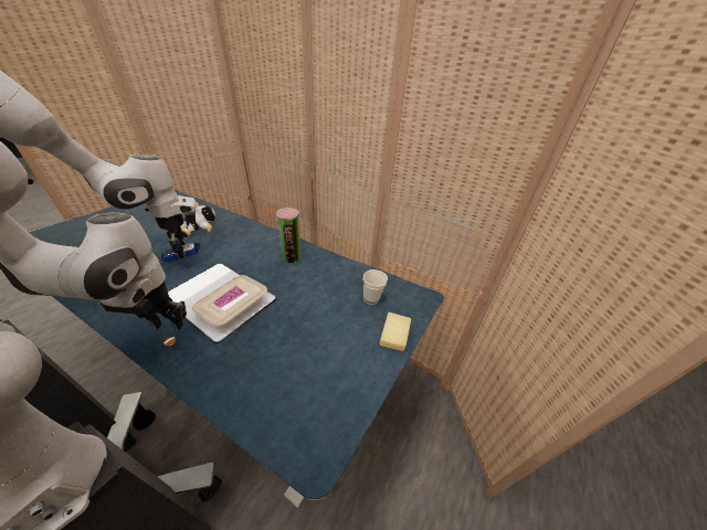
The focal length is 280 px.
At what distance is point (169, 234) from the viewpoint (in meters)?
0.905

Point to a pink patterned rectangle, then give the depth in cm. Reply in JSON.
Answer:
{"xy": [234, 297], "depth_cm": 85.7}

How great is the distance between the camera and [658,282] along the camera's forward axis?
553mm

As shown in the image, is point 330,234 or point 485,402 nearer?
point 485,402

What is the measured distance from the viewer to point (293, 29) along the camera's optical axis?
1.110 metres

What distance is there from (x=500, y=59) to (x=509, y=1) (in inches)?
4.44

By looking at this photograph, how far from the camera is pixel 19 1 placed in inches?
42.61

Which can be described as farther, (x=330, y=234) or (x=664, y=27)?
(x=330, y=234)

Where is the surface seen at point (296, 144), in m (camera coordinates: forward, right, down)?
(1.395, -0.286, -0.608)

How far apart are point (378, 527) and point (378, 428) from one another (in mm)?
341

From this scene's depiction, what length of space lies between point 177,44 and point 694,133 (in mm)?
1806

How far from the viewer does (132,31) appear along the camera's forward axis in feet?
4.052

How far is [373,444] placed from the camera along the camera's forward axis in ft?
4.129

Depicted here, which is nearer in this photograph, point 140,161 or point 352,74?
point 140,161

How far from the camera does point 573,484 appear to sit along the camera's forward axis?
3.917 feet

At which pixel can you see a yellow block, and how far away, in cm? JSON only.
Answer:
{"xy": [397, 334], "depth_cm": 82.4}

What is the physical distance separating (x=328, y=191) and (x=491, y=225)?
0.780 metres

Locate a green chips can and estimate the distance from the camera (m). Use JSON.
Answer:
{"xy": [286, 226], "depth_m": 0.978}

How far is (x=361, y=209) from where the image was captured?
4.132ft

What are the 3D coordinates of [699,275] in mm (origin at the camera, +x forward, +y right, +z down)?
(494, 617, 19)
